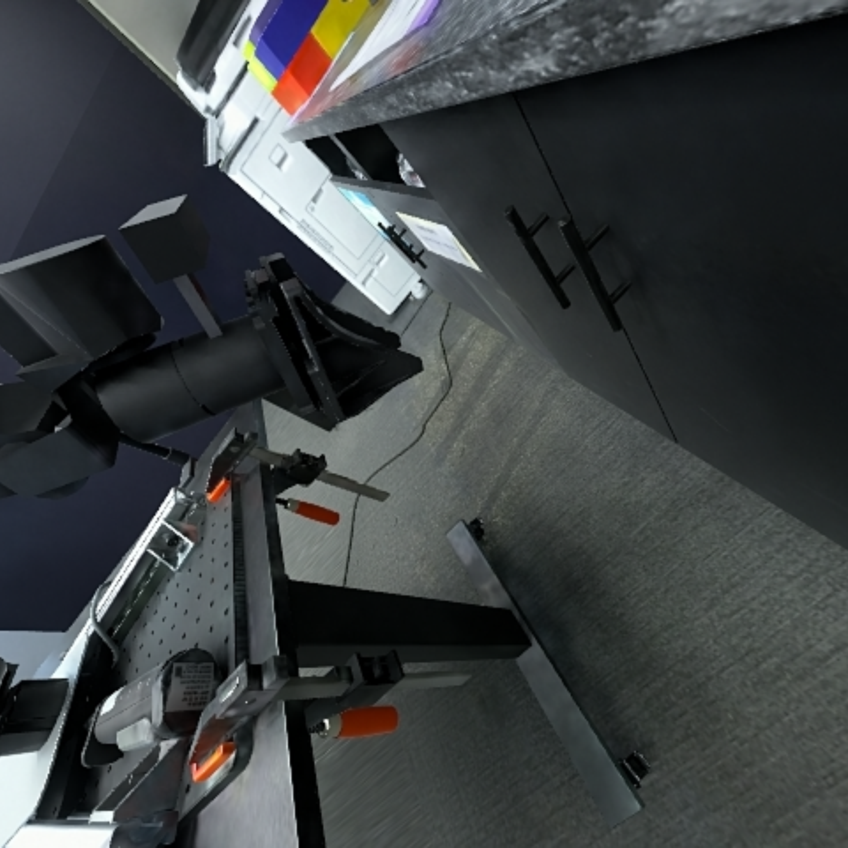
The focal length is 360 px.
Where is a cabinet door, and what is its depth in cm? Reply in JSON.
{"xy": [421, 204], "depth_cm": 66.1}
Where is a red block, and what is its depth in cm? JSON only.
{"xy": [304, 64], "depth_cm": 81.0}
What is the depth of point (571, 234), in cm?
30.2
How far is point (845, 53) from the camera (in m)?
0.132
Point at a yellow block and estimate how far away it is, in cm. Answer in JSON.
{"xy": [334, 18], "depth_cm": 80.1}
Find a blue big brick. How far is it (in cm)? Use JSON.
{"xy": [271, 48], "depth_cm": 77.2}
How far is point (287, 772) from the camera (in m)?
0.220
